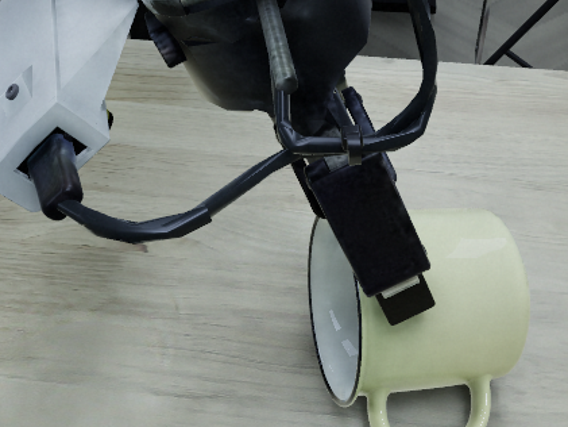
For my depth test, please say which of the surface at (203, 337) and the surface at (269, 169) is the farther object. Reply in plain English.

The surface at (203, 337) is more distant.

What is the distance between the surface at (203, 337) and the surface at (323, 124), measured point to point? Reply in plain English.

approx 0.190m

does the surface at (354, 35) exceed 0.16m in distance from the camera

Yes

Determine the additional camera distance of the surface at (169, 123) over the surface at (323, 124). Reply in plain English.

0.299m, approximately.

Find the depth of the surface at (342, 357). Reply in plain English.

0.471m from the camera.

